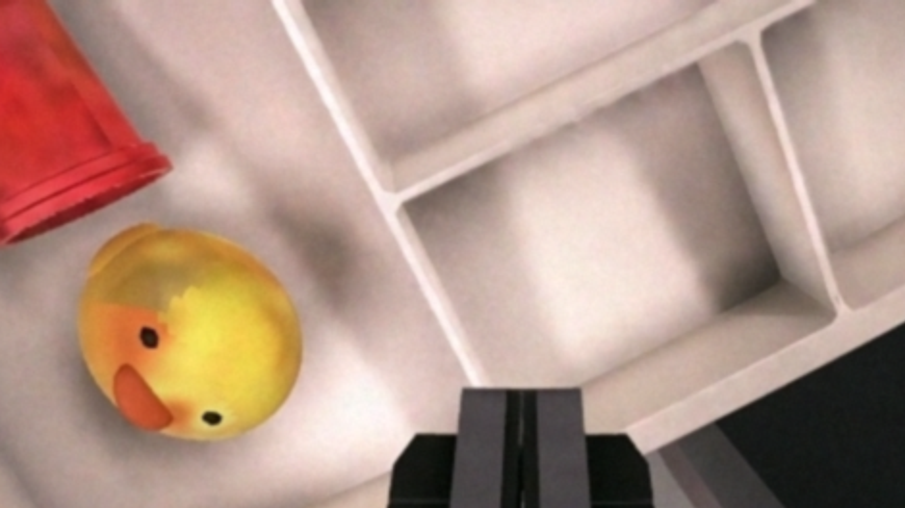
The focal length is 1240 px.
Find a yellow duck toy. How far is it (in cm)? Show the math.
Pixel: (203, 376)
Opposite edges: (79, 309), (301, 360)
Size in pixels = √((301 − 79)² + (360 − 309)²) = 228 px
Real size ≈ 3.5 cm
Depth = focal length × real size ÷ size in pixels = 1240 × 3.5 ÷ 228 = 19.0 cm
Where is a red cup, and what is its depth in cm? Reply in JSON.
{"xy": [10, 52], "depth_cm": 18.0}
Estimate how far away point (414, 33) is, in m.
0.207
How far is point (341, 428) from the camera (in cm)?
22.6
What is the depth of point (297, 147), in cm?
21.0
